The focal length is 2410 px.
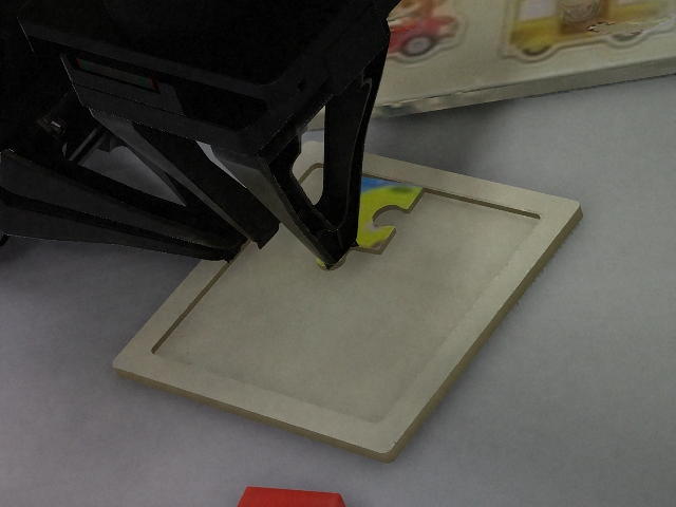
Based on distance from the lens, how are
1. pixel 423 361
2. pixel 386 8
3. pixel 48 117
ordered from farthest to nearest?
pixel 48 117, pixel 423 361, pixel 386 8

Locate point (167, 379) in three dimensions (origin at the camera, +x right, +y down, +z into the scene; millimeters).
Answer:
(-51, 38, 726)

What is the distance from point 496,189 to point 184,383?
0.374ft

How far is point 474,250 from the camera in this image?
730mm

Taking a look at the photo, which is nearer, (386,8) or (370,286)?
(386,8)

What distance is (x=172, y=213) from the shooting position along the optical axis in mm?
758

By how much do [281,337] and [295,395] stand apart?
27mm

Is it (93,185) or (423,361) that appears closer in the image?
(423,361)

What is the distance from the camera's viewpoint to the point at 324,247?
725 millimetres

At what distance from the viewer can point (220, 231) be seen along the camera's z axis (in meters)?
0.76

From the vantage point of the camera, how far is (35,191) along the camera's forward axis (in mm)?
750

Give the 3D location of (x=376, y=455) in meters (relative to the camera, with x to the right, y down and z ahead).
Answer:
(0.011, 0.057, 0.678)

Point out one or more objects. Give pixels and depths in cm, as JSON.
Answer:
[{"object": "wooden puzzle tray", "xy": [236, 334], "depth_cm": 73.6}]

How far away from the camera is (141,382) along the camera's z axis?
73.5 centimetres

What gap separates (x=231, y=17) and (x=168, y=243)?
127 mm

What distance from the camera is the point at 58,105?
751 mm

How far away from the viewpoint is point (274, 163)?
2.224 ft

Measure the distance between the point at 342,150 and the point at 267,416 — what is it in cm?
8.1
